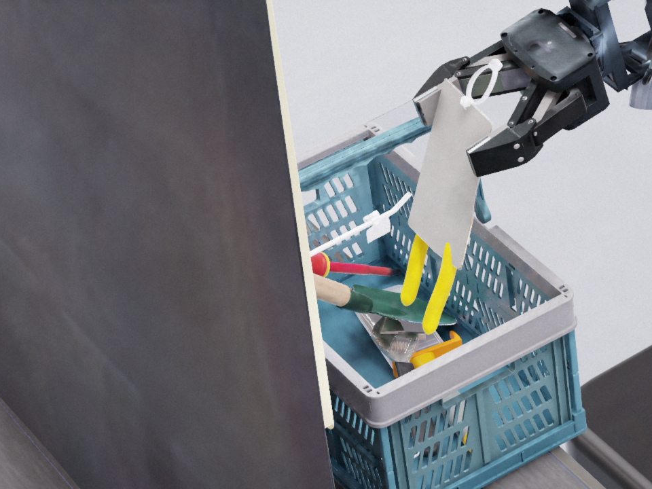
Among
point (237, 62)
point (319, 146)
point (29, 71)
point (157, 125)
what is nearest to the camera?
point (237, 62)

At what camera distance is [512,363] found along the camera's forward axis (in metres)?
2.743

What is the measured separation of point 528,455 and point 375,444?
0.495 ft

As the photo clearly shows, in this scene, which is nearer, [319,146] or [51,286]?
[51,286]

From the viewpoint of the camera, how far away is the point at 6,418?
2922 mm

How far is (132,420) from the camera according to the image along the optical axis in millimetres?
2626

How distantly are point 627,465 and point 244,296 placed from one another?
1.286m

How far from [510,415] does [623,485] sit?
0.691 m

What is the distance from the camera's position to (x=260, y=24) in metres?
2.088

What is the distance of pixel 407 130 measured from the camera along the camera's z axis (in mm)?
2741

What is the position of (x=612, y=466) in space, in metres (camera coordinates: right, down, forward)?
(0.294, 0.228, 3.526)

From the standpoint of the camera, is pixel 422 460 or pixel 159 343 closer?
pixel 159 343

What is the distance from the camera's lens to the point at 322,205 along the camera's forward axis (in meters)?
2.941

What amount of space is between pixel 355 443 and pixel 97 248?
1.112ft

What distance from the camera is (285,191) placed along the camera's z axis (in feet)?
7.125

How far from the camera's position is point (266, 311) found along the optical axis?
2280mm

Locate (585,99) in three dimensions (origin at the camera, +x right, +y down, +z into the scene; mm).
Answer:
(201, -112, 2655)

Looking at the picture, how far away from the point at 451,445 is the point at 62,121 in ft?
1.741

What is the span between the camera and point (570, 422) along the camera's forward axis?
2813 mm

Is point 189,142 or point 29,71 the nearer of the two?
point 189,142

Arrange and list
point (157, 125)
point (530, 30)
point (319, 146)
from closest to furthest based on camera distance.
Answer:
point (157, 125), point (530, 30), point (319, 146)

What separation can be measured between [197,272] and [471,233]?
0.529 meters

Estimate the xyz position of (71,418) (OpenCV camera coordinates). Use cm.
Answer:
(-20.5, 14.1, 277.6)
